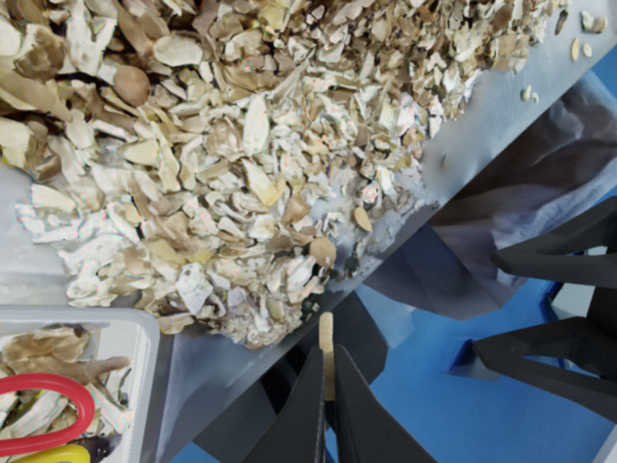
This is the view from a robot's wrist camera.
* **d(pixel (26, 143), pixel (570, 17)) (cm):** 68
* **3D dist pixel (296, 196) to pixel (395, 21) (cm):** 21
* **depth of pixel (570, 17) (cm):** 46
* **farther from viewpoint pixel (340, 441) vs pixel (26, 143):** pixel (26, 143)
* **closest to lens, pixel (395, 21) or pixel (19, 206):** pixel (19, 206)
